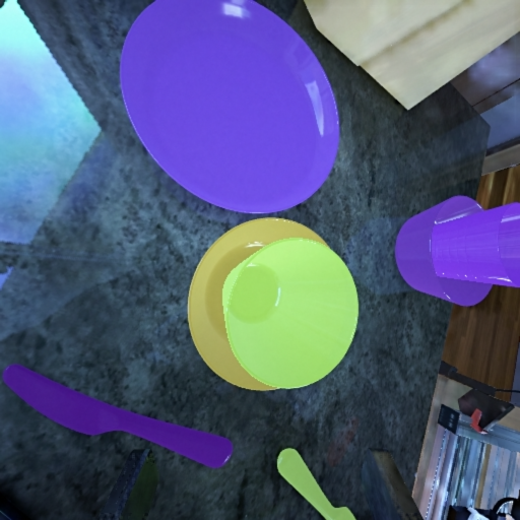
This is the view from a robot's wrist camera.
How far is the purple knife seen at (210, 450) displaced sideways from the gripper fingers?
Estimate: 4.0 cm to the left.
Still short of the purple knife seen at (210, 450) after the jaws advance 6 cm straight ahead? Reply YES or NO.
NO
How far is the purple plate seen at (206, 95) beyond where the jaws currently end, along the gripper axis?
About 15.1 cm.
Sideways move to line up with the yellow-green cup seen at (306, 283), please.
Something like 3.5 cm to the right.
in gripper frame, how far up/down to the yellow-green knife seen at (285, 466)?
The gripper should go 13.3 cm down.
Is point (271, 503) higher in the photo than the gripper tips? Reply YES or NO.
NO.
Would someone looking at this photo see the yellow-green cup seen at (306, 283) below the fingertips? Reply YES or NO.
NO.
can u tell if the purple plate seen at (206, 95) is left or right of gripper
Hmm, left.
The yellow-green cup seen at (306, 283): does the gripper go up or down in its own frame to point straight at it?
Move up.
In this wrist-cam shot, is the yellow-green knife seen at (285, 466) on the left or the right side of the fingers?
I'm going with right.
